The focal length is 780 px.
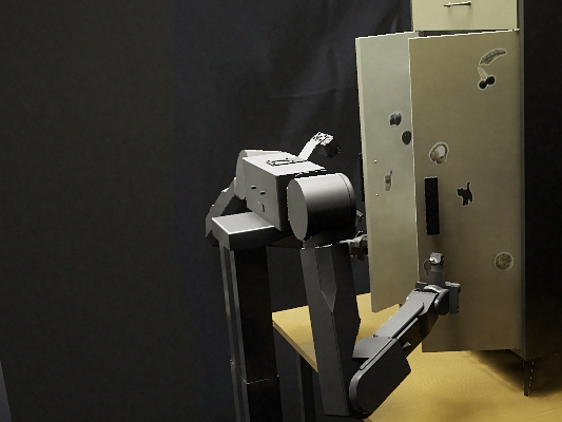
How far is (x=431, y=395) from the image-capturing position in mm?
1998

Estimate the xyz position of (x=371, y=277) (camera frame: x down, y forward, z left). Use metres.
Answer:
(0.188, 2.201, -0.255)

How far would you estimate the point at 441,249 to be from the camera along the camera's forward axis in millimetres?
1872

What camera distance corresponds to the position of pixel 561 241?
1.854 m

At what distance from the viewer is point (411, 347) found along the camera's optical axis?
1.641 metres

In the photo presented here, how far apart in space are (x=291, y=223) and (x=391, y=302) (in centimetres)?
78.4

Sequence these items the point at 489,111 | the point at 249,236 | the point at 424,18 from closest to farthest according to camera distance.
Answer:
the point at 249,236 < the point at 489,111 < the point at 424,18

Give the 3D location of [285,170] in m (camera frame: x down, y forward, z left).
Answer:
(-0.084, 1.624, -0.009)

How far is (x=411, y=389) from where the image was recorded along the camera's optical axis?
203.5cm

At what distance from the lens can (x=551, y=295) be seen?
1880 mm

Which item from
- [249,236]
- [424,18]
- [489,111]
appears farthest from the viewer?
[424,18]

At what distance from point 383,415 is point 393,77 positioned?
89.2 cm

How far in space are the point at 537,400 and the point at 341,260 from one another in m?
0.760

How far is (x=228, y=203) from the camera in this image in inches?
79.17

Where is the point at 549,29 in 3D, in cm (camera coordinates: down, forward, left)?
(-40.2, 172.5, -59.4)

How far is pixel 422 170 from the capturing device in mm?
1828

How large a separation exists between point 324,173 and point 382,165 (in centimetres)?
58.1

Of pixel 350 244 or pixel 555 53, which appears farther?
pixel 350 244

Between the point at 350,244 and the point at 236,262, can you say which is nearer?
the point at 236,262

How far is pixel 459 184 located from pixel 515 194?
13.2cm

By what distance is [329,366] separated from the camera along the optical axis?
1.492 m

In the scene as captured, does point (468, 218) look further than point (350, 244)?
No

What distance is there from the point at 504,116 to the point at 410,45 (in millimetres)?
269
